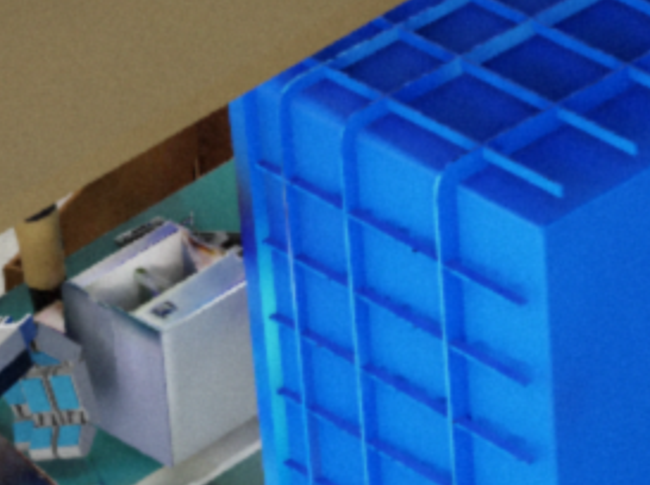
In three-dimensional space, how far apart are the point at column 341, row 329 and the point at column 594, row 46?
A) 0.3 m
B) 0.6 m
A)
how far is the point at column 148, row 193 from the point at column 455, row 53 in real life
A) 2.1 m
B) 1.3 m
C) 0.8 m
B)
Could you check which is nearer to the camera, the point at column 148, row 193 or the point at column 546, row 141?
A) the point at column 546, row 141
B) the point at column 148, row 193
A)
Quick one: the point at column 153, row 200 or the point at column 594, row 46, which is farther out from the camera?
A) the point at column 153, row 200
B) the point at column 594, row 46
A)
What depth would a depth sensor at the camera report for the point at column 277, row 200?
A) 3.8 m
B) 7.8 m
A)
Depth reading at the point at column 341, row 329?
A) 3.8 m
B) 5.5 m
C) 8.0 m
A)
